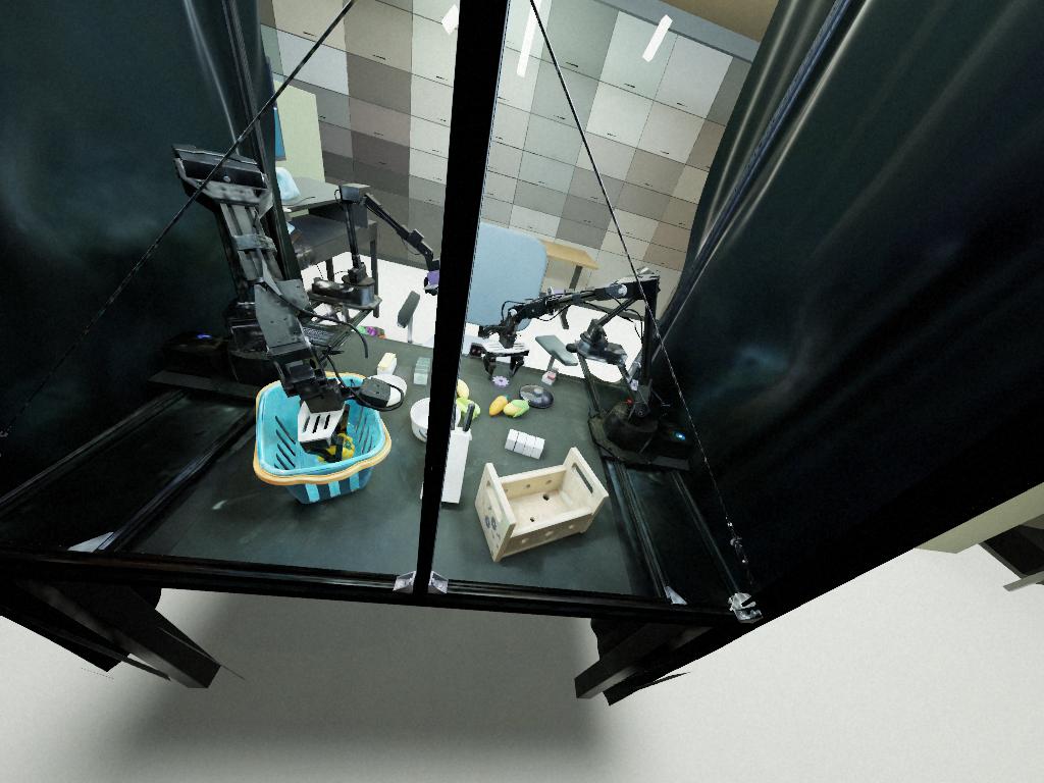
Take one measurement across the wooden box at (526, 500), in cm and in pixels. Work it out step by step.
Actual size ≈ 23.8 cm
Opposite edges: (479, 516), (596, 477)
Size in the image = √((596 - 479)² + (516 - 477)²) = 123 px
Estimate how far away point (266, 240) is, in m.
0.459
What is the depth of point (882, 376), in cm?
44.9
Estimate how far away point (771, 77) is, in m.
0.806
